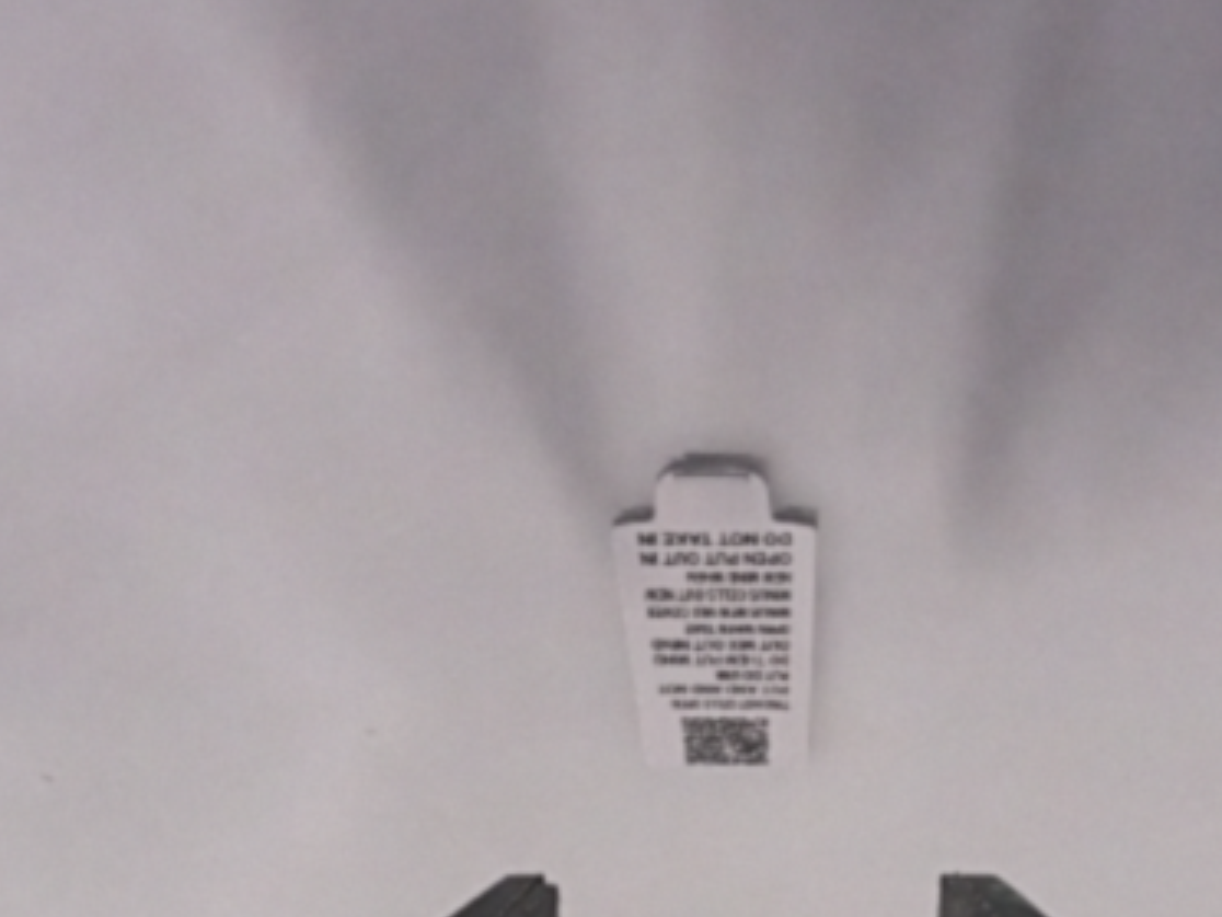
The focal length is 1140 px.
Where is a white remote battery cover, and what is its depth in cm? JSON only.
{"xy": [747, 603], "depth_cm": 14.0}
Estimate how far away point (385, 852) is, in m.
0.192
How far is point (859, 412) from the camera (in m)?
0.121
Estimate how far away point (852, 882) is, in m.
0.198
